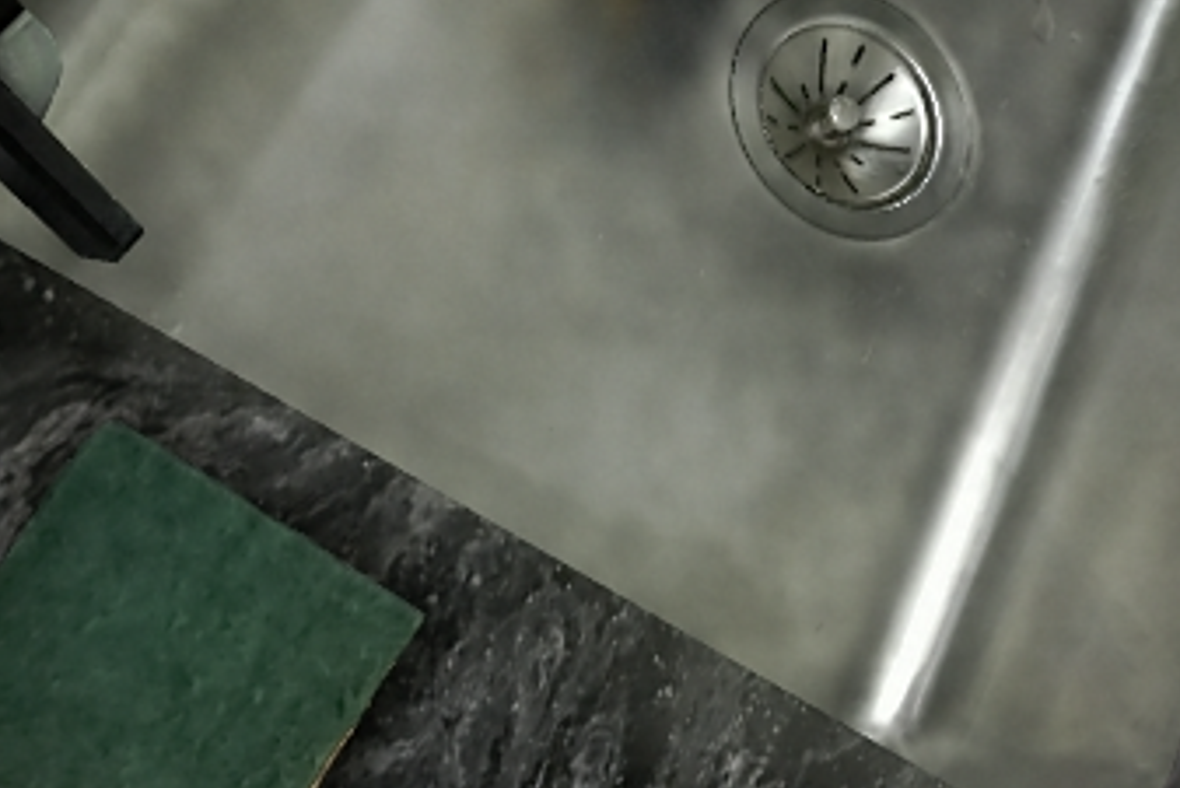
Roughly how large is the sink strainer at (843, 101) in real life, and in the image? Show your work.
Actual span ≈ 8.2 cm
Endpoints: (843, 25), (843, 202)
Apparent span = 202 − 25 = 177 px
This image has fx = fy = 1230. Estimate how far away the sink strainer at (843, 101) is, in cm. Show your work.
Depth = focal length × actual span / apparent span = 1230 × 8.2 / 177 = 57.0 cm
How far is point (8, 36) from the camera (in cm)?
19.3
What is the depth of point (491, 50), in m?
0.477
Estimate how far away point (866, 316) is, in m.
0.510
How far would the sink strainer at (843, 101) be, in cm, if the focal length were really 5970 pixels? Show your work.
Depth = focal length × actual span / apparent span = 5970 × 8.2 / 177 = 276.6 cm
